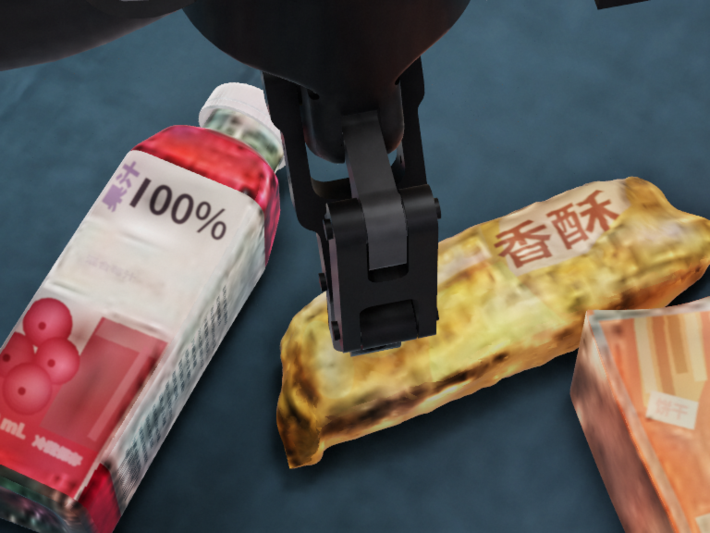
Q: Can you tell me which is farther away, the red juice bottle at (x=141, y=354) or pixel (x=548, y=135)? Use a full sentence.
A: Of the red juice bottle at (x=141, y=354) and pixel (x=548, y=135), the more remote from the camera is pixel (x=548, y=135).
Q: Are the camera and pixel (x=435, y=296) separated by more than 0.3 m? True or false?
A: True
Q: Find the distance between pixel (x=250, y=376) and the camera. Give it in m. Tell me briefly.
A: Measured from the camera, pixel (x=250, y=376) is 0.688 m away.
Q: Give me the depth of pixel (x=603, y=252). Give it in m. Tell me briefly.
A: The camera sees pixel (x=603, y=252) at a depth of 0.672 m.
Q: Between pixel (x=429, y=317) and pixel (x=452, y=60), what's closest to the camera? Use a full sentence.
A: When pixel (x=429, y=317) and pixel (x=452, y=60) are compared by distance to the camera, the closer is pixel (x=429, y=317).
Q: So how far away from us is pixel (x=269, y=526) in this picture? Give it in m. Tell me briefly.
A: The camera is separated from pixel (x=269, y=526) by 0.657 m.
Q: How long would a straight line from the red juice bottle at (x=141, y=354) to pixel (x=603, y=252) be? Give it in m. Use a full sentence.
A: In the real scene, the red juice bottle at (x=141, y=354) and pixel (x=603, y=252) are separated by 0.174 m, point to point.
